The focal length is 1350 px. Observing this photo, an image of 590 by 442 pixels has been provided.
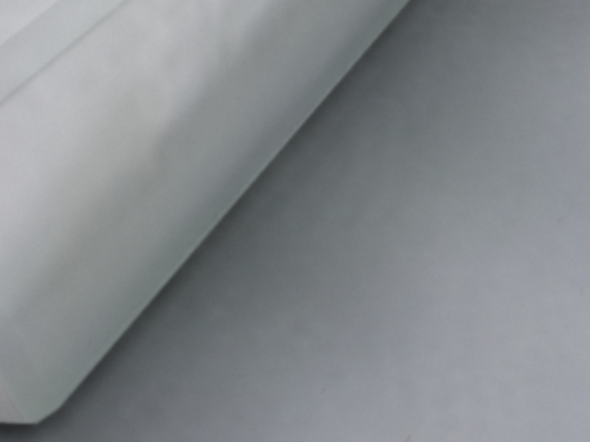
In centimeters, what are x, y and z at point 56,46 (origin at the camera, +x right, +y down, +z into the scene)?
(-2.2, -1.6, 12.4)

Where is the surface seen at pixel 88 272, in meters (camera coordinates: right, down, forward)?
(-0.022, 0.005, 0.143)

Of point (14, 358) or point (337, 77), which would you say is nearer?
point (14, 358)

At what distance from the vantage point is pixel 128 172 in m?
0.14

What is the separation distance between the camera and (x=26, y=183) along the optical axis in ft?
0.41

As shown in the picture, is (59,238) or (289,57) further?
(289,57)

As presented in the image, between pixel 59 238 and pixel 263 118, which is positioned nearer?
pixel 59 238

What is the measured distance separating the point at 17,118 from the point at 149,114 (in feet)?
0.07

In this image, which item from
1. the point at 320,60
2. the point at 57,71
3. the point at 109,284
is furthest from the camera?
the point at 320,60

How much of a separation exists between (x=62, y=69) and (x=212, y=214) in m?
0.04

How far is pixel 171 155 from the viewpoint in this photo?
14.9 centimetres

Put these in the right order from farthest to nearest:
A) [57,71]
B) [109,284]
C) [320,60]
1. [320,60]
2. [109,284]
3. [57,71]

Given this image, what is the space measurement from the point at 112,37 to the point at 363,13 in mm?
58

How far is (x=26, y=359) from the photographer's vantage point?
0.458 feet

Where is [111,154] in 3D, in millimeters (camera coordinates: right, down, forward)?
(-18, -7, 137)

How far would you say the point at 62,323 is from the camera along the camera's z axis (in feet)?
0.47

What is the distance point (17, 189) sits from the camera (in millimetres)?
125

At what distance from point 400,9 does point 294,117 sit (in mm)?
31

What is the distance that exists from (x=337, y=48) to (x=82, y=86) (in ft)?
0.19

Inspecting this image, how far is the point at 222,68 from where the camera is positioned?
0.15m

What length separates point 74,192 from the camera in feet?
0.44

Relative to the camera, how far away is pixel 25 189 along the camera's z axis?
0.13 metres
